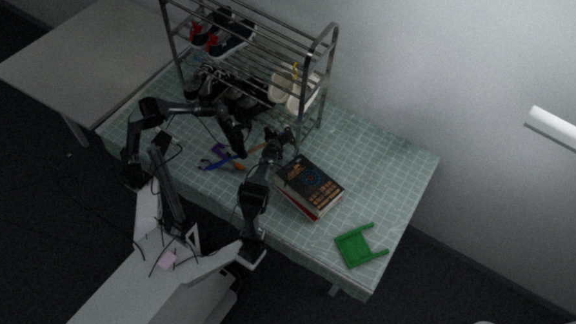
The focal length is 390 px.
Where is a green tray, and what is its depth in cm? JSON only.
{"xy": [349, 246], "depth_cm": 163.0}
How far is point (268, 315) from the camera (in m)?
2.214
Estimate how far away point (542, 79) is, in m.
1.360
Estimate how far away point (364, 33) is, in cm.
159.0
